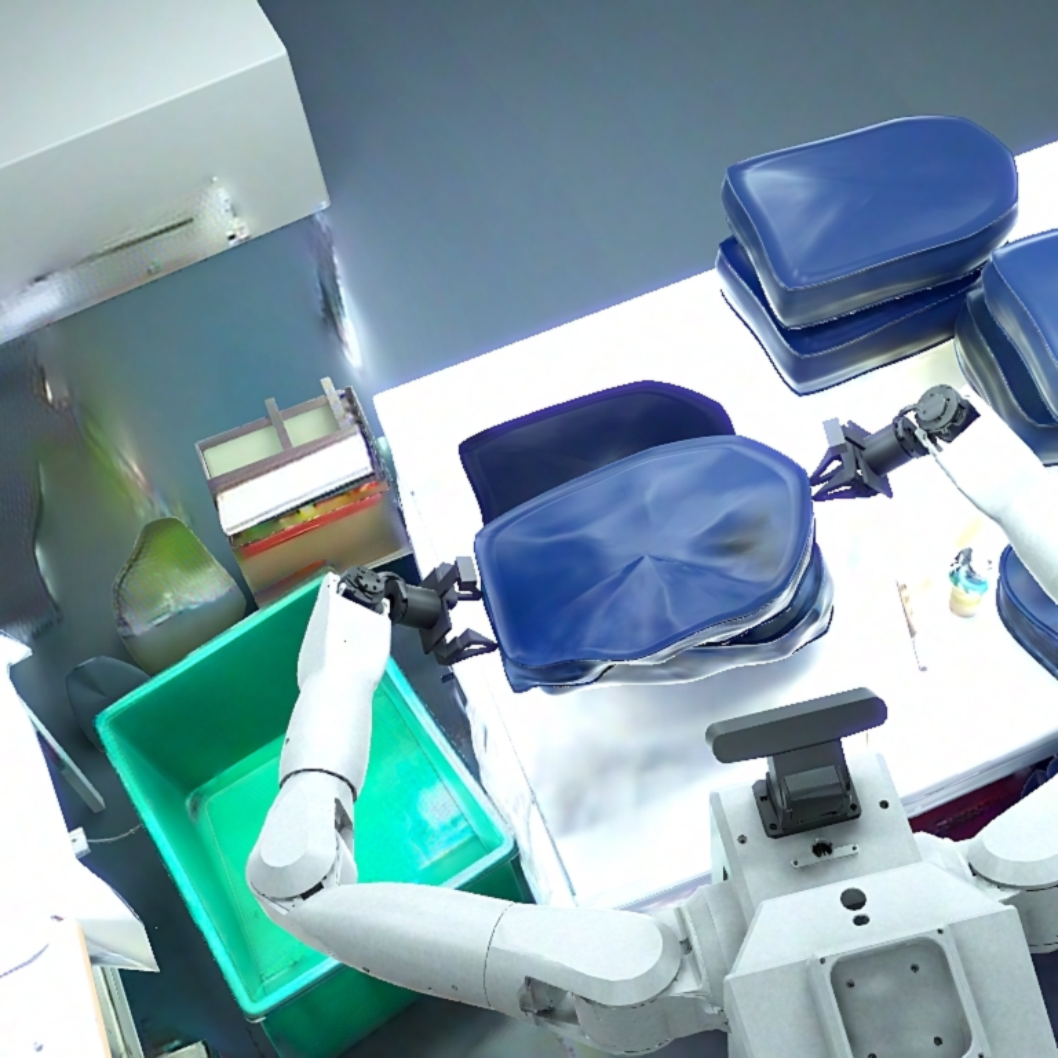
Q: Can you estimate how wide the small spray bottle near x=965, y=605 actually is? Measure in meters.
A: 0.06
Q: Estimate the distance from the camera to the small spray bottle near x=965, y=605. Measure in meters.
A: 2.62
